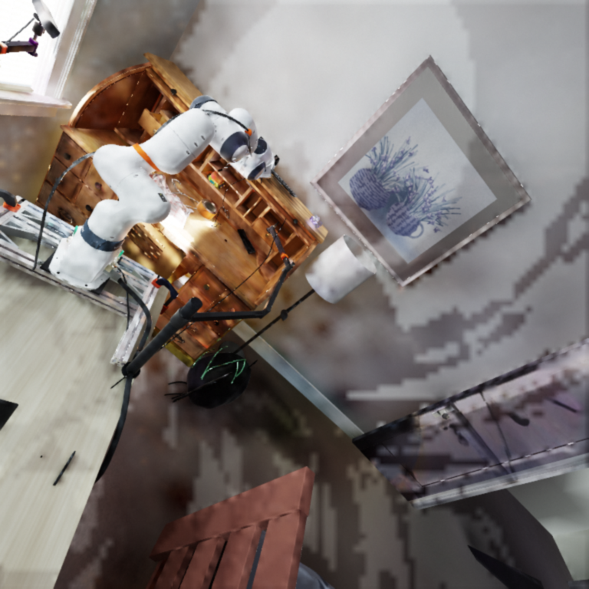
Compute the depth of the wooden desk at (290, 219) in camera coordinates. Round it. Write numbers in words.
Five feet.
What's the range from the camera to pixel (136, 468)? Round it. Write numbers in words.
Five feet.
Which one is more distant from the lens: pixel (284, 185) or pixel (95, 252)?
Pixel (284, 185).
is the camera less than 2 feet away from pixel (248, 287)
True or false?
False.
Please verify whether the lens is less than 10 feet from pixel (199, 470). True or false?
True.
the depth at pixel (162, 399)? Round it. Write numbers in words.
Six feet.
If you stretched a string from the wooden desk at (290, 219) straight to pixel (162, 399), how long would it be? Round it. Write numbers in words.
Four feet.
